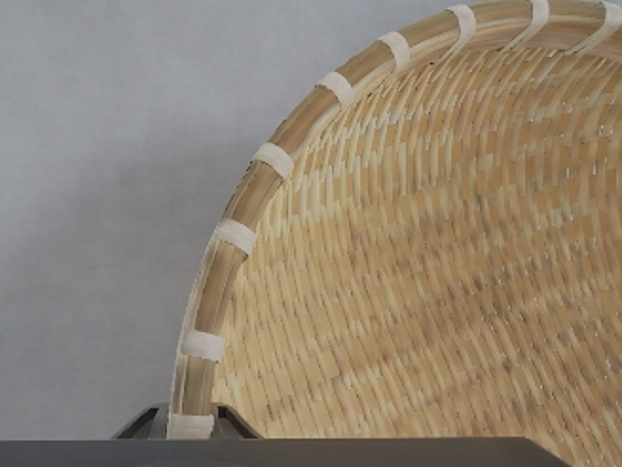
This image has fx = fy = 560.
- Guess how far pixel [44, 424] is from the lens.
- 24.2 cm
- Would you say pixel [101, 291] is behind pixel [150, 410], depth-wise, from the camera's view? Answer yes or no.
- yes
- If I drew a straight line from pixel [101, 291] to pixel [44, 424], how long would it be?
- 6.4 cm
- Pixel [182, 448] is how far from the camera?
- 8.7 cm
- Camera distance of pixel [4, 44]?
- 23.7 cm
